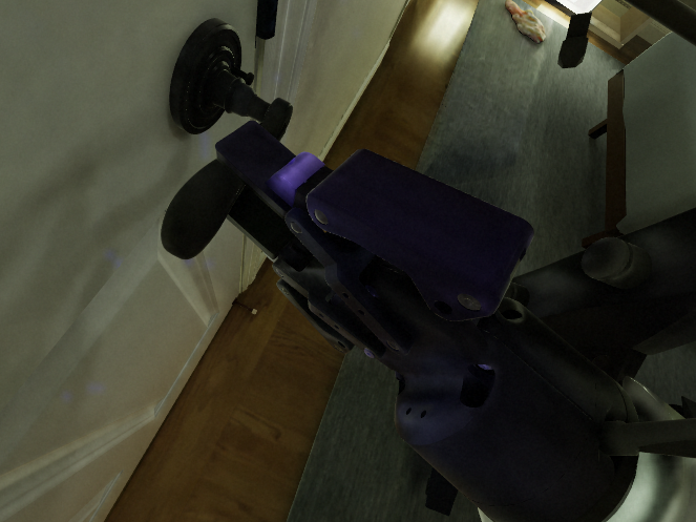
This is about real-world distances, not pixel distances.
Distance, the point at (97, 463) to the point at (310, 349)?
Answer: 67.3 centimetres
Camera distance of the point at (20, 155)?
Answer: 9.5 centimetres
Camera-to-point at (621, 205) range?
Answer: 135.9 centimetres
